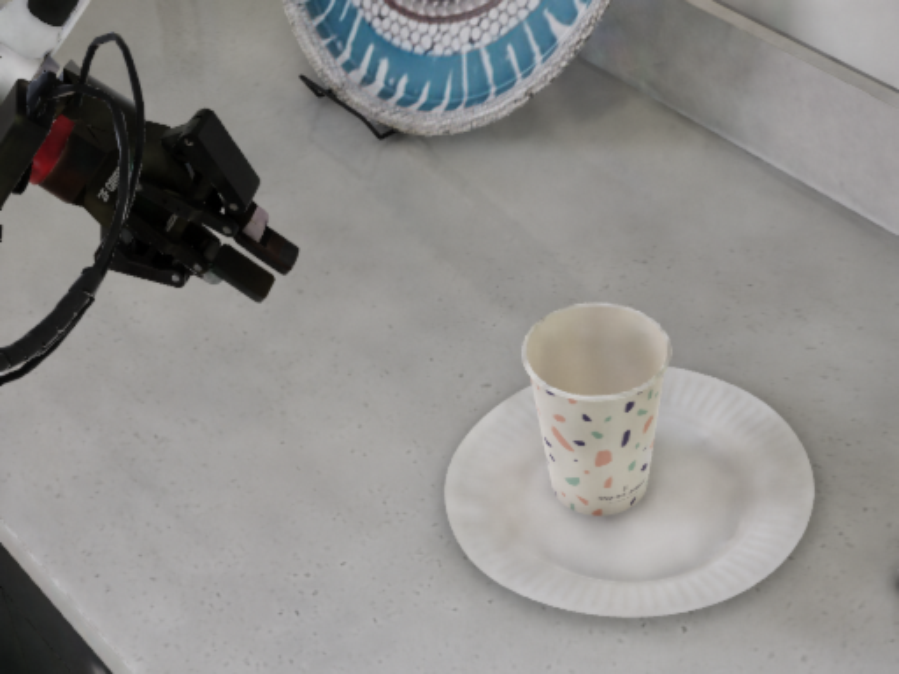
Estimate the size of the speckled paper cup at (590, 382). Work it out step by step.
Physical size: about 12.9 cm
Opposite edges: (567, 507), (605, 303)
Size in the image = sqrt((605 - 567)^2 + (507 - 303)^2) = 208 px
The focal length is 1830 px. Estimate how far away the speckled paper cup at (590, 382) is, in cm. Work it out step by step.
Depth = focal length * physical size / size in the image = 1830 * 12.9 / 208 = 113.5 cm
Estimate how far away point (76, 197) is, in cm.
107.1
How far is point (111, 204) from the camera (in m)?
1.084
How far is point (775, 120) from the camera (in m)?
1.383
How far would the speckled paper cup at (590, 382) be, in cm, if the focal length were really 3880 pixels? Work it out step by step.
Depth = focal length * physical size / size in the image = 3880 * 12.9 / 208 = 240.6 cm
